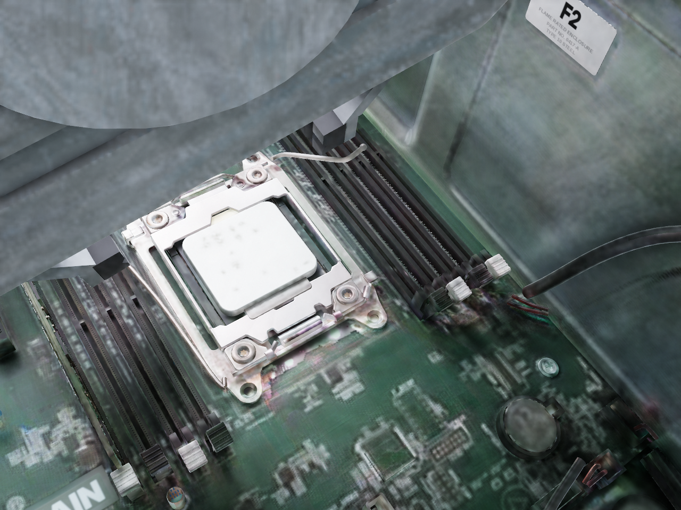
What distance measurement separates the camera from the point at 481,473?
0.236 metres

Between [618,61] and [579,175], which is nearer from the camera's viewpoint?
[618,61]

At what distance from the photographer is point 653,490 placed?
248mm

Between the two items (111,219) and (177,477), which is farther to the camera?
(177,477)

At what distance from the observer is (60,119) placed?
106 millimetres

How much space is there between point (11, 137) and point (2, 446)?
142 millimetres

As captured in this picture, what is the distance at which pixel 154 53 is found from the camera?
0.300 feet

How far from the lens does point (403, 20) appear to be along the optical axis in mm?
174

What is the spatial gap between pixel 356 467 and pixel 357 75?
0.435 feet

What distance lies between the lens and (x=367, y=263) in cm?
27.9

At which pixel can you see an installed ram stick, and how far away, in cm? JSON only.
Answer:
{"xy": [92, 417], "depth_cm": 20.0}

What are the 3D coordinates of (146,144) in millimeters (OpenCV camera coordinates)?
(-44, -25, 153)

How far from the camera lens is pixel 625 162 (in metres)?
0.210

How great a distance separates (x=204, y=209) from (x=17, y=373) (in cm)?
9.3

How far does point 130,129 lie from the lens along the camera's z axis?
149 millimetres

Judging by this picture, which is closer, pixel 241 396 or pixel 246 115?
pixel 246 115

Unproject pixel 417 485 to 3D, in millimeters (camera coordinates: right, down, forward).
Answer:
(27, 80, 232)

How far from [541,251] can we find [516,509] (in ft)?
0.317
